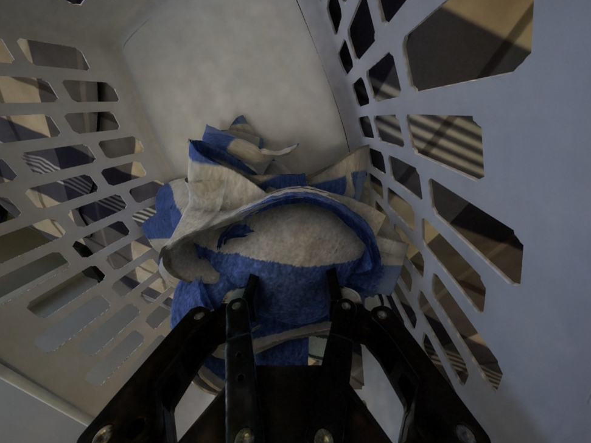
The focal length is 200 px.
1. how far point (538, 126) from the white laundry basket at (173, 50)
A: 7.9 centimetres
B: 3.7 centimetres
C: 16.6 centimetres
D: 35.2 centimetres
D
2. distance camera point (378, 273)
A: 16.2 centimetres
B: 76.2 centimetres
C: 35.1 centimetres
A
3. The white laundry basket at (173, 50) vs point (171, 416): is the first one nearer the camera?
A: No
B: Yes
A
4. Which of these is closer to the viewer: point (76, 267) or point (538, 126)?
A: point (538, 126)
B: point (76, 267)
A
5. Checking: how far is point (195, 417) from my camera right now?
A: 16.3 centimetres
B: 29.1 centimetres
B
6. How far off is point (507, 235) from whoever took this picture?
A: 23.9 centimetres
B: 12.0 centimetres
A
